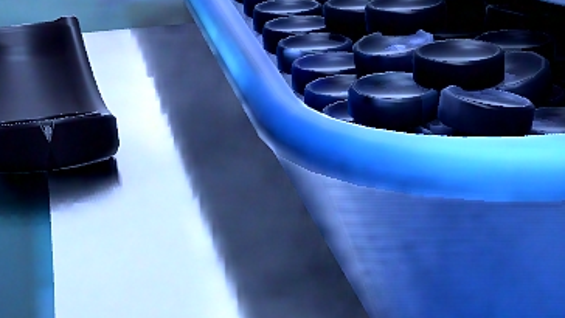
(1) the depth at the elongated black casing at (42, 101)?
Solution: 324 millimeters
(2) Compute the depth of pixel (374, 50) in camera coordinates.
Solution: 314 millimeters
(3) Check whether the distance from the camera to pixel (422, 272) is below 100 millimeters.
Solution: no
(4) Please verify whether the lens is less than 300 millimeters from pixel (354, 284).
Solution: yes
(5) I'm checking: pixel (171, 48) further than 200 millimeters from the camera?
Solution: yes
(6) please estimate depth for pixel (225, 67)
Solution: 230 millimeters
(7) Pixel (371, 92): less than 500 millimeters from camera?
Solution: yes
(8) Work out how far pixel (289, 213) is from the camera's viewpoint.
Solution: 271 millimeters
